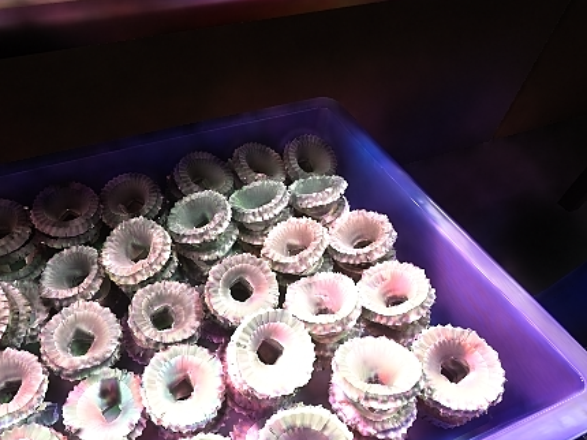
Okay, pixel <184, 357> versus pixel <245, 237>: which one's closer to the camera?

pixel <184, 357>

what is distance of pixel <134, 306> to the camera
Report lengths in centimetres. Just the number.

35.4

Quick one: depth of pixel <10, 302> in centimetres? Just the number.

34.2

Give the depth of pixel <455, 157> relative to the camera. Report lengths in centimetres. Just the number.

137.2

For this image, determine the depth of pixel <225, 376>. Report lengths in centimetres. Just the number.

35.2

What's the depth of pixel <82, 428> in this frame in centimetres? Just the number.

30.7

